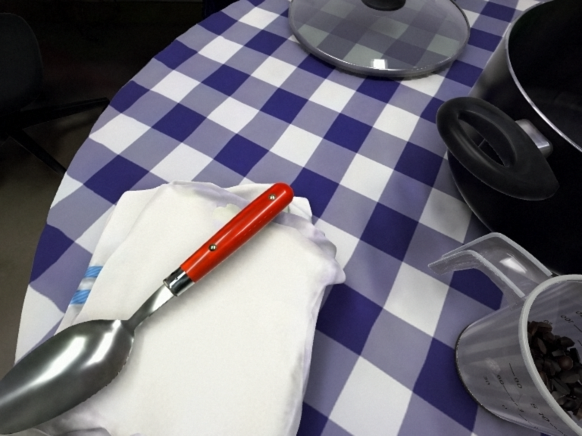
Estimate the extra distance from the camera to pixel [252, 80] compared with pixel [34, 306].
13.5 centimeters
Estimate the camera's range to the red-handled spoon near [25, 389].
14.8 centimeters
Tell me the distance between pixel [152, 344] and the red-handled spoon near [25, 389].
5.8 centimeters
What's the 3D distance pixel [30, 147] to pixel [56, 140]?
22.5 centimeters
Please tell me the depth of pixel [56, 140] as seen from the camera.
125.6 centimeters
Range to pixel [10, 378]?
14.8 centimeters
camera to pixel [152, 344] longer than camera to pixel [30, 147]? Write 1 for yes and 0 for no.
0
